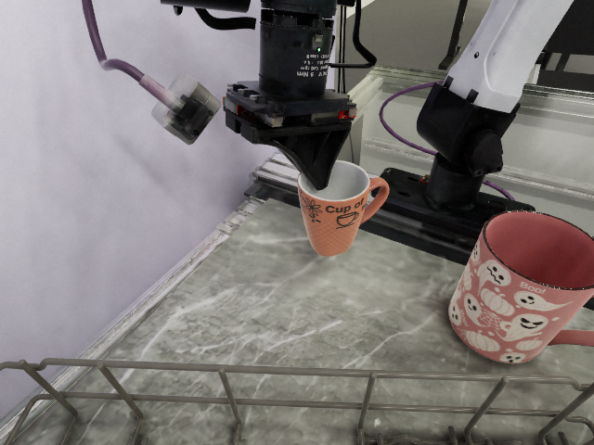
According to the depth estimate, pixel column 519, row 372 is 31.4 centimetres from the camera.
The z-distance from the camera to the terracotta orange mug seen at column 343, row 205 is 31.0 centimetres.
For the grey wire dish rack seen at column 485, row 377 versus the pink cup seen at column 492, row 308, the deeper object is the pink cup.
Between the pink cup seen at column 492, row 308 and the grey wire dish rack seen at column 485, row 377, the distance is 8.0 centimetres.
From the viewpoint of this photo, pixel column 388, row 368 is 32.1 centimetres away.
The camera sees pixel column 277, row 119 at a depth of 24.8 centimetres.
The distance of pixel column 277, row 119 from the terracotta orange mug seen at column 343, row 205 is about 10.2 centimetres.
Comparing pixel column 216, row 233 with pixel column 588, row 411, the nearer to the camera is pixel column 588, row 411.
